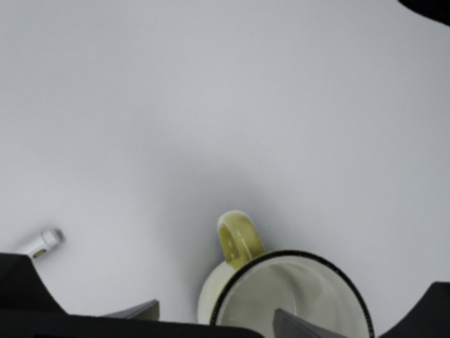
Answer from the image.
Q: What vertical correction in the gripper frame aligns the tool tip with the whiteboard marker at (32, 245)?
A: down: 16 millimeters
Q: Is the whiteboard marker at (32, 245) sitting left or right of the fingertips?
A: left
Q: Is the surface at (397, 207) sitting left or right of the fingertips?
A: right
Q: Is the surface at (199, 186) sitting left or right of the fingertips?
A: left
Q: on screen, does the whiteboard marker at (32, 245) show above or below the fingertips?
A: above
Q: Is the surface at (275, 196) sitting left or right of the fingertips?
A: right
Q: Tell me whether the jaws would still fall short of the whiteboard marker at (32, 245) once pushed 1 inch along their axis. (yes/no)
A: yes
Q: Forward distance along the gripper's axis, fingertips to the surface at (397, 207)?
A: 151 millimeters
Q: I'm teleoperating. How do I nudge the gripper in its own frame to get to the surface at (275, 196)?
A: right: 49 millimeters; down: 11 millimeters; forward: 134 millimeters
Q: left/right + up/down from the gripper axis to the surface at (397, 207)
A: right: 171 millimeters; down: 28 millimeters
